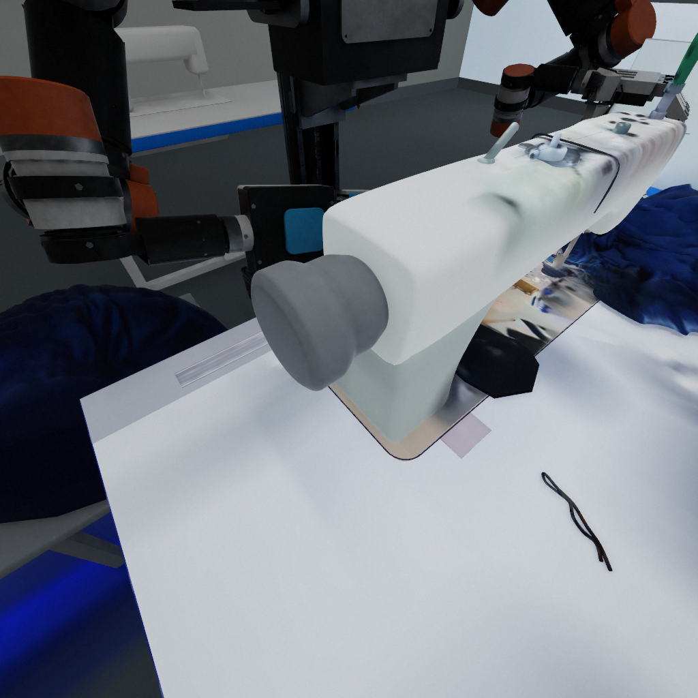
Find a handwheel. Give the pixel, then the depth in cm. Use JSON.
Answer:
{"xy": [320, 307], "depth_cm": 18.8}

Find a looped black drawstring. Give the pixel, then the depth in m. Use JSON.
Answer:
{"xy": [569, 500], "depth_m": 0.302}

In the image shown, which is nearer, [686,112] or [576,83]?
[686,112]

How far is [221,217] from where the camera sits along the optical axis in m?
0.359

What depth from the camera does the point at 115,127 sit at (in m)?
0.452

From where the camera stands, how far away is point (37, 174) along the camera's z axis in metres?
0.252

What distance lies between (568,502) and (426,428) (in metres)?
0.143

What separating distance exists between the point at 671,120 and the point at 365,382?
479mm

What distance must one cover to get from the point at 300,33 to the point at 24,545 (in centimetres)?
102.2

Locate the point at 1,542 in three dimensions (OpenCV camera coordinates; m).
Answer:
(-0.617, 0.343, 0.571)

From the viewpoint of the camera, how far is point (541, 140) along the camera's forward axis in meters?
0.330

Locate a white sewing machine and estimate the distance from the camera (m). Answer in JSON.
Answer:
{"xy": [550, 194], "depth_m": 0.250}

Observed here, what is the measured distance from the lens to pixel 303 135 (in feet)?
2.940

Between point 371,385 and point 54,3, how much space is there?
604 millimetres

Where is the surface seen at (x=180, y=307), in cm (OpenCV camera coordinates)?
(-40.7, -10.0, 77.6)

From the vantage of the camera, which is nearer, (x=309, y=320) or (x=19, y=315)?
(x=309, y=320)

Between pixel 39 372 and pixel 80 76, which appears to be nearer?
pixel 80 76

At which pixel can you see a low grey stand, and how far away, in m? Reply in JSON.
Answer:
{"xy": [12, 538], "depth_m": 0.575}

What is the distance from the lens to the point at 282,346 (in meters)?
0.225

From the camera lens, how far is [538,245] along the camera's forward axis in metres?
0.276

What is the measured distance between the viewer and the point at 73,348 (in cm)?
53.2
